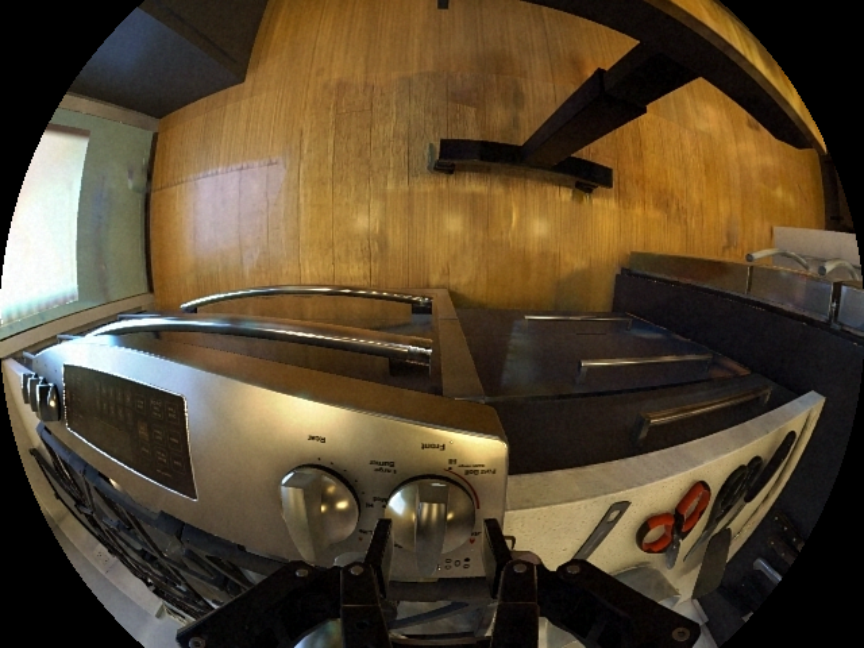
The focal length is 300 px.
Input: Say how the jaws should travel, in their own frame, to arrive at the black scissors. (Unit: centimeters) No need to be exact.
Output: 32 cm to the right, 8 cm down, 6 cm forward.
Input: To aim the TCP right at the red handled shears, is that up or down in the image?
Output: Down.
Input: Looking at the image, does the red handled shears sit to the right of the end effector?
Output: Yes.
Input: Please say distance from gripper finger tip until the black stove grate at <166, 525>. (Unit: centimeters) No need to be exact.
Output: 26 cm.
Input: Which gripper-frame move puts the fingers right at the surface at <216, 455>? (Unit: centimeters) No need to be exact.
Output: 16 cm to the left, 1 cm up, 4 cm forward.
Input: How far should I advance the hand so its fingertips are level with the red handled shears? (Unit: centimeters) No need to be exact.
Output: 7 cm.
Input: how far till the fingertips are even with the surface at <297, 328>
(Unit: centimeters) No need to be exact.
Output: 15 cm.
